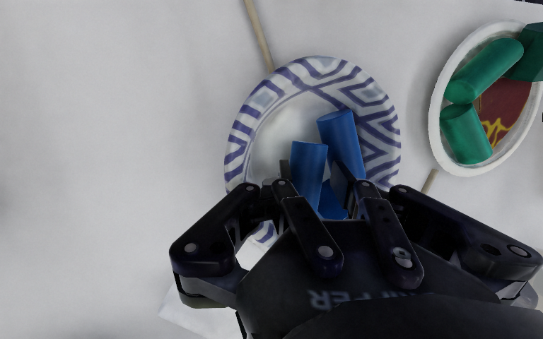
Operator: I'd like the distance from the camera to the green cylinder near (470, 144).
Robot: 21cm
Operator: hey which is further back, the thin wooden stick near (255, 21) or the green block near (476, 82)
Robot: the green block
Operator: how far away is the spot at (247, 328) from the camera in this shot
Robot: 6cm
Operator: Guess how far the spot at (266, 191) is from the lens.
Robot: 12cm
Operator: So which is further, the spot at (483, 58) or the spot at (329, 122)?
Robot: the spot at (483, 58)
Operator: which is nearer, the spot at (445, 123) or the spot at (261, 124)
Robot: the spot at (261, 124)
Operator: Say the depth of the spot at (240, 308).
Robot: 6cm
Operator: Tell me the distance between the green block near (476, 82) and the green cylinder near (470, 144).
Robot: 6cm
